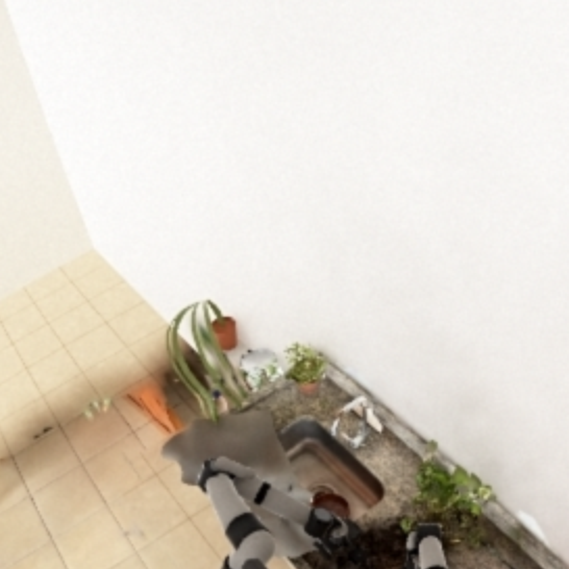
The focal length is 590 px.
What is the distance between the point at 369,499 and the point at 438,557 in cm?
73.1

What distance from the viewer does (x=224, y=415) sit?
6.806 ft

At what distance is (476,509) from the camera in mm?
1514

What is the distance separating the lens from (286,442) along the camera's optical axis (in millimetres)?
2072

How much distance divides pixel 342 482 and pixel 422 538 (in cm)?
72.7

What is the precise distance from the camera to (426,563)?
1.193 metres

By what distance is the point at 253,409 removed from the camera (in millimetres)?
2112

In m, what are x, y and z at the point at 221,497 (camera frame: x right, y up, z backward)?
(-0.144, -0.493, -1.300)

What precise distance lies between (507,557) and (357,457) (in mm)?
603

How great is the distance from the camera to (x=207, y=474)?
54.43 inches

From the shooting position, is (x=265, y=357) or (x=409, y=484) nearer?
(x=409, y=484)

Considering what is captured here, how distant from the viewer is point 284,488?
174.7 centimetres

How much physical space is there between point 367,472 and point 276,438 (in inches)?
13.27

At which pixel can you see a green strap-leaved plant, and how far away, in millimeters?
(221,340), 2780 millimeters

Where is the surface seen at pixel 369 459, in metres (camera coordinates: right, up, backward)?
(0.291, -0.575, -1.885)

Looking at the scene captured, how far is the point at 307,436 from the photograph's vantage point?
210.9cm
